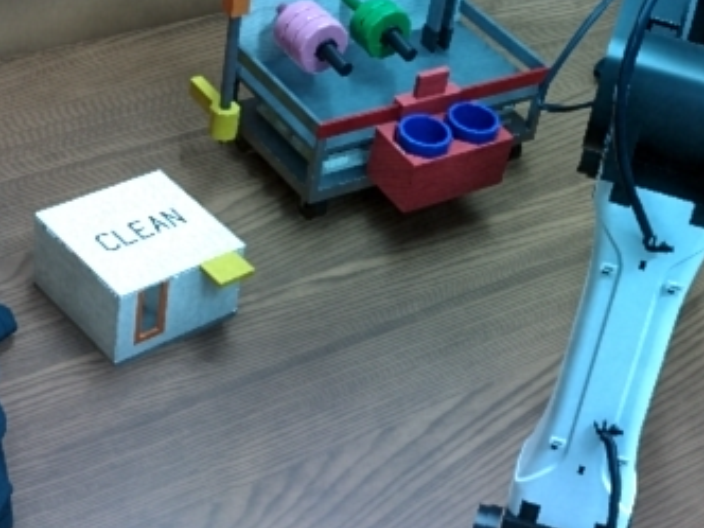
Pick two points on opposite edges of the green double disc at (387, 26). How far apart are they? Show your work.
True size ≈ 4.7 cm
Edge pixels: (364, 50), (404, 10)
Size in pixels = √((404 - 364)² + (50 - 10)²) = 57 px
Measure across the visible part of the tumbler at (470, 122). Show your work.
True size ≈ 4.2 cm
Edge pixels: (447, 117), (497, 129)
Size in pixels = √((497 - 447)² + (129 - 117)²) = 51 px
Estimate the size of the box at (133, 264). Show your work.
True size ≈ 13.6 cm
Edge pixels: (48, 302), (222, 226)
Size in pixels = √((222 - 48)² + (302 - 226)²) = 190 px
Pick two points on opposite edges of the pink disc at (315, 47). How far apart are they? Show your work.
True size ≈ 4.6 cm
Edge pixels: (299, 64), (340, 23)
Size in pixels = √((340 - 299)² + (64 - 23)²) = 58 px
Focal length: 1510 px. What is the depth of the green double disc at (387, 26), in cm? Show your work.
Depth = focal length × true size / size in pixels = 1510 × 4.7 / 57 = 124.5 cm
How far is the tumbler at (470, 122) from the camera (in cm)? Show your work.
Depth = focal length × true size / size in pixels = 1510 × 4.2 / 51 = 124.4 cm
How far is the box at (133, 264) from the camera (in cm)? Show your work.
Depth = focal length × true size / size in pixels = 1510 × 13.6 / 190 = 108.1 cm
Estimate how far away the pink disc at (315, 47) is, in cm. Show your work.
Depth = focal length × true size / size in pixels = 1510 × 4.6 / 58 = 119.8 cm
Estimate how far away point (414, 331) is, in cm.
115.1
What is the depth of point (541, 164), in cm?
137.3
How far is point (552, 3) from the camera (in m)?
1.63
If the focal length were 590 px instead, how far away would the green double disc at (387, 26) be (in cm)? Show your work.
Depth = focal length × true size / size in pixels = 590 × 4.7 / 57 = 48.6 cm
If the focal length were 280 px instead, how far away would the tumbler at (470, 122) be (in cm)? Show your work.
Depth = focal length × true size / size in pixels = 280 × 4.2 / 51 = 23.1 cm
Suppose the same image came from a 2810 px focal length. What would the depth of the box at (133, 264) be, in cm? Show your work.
Depth = focal length × true size / size in pixels = 2810 × 13.6 / 190 = 201.1 cm
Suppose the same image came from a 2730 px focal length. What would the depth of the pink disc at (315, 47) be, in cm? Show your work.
Depth = focal length × true size / size in pixels = 2730 × 4.6 / 58 = 216.5 cm
